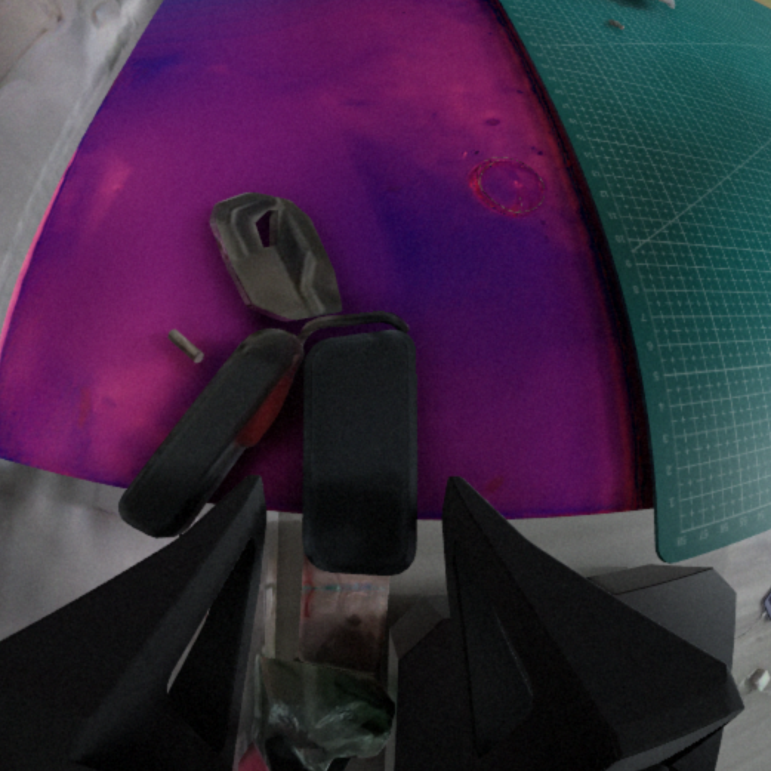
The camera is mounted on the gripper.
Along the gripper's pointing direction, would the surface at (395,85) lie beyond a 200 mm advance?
No
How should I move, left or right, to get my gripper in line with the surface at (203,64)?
Left
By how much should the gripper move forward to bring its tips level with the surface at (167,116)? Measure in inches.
5.0 in
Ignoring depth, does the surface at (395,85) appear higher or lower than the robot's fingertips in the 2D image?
Higher
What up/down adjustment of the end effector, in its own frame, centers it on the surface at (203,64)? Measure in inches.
4.5 in up
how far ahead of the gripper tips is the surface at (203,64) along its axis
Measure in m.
0.155 m
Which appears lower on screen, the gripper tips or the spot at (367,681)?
The spot at (367,681)
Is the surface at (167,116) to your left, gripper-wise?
Yes
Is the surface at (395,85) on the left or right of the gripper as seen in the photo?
Right
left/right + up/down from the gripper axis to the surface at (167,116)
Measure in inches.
3.3 in to the left and 3.5 in up
